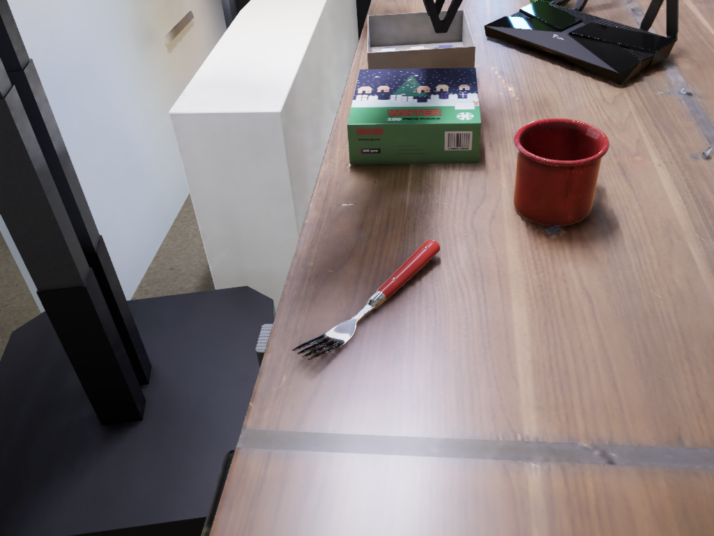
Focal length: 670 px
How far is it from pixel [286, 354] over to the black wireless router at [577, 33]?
28.1 inches

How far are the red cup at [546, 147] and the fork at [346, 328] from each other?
12.1 inches

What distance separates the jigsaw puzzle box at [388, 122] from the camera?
30.8 inches

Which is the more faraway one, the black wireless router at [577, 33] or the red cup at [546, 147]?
The black wireless router

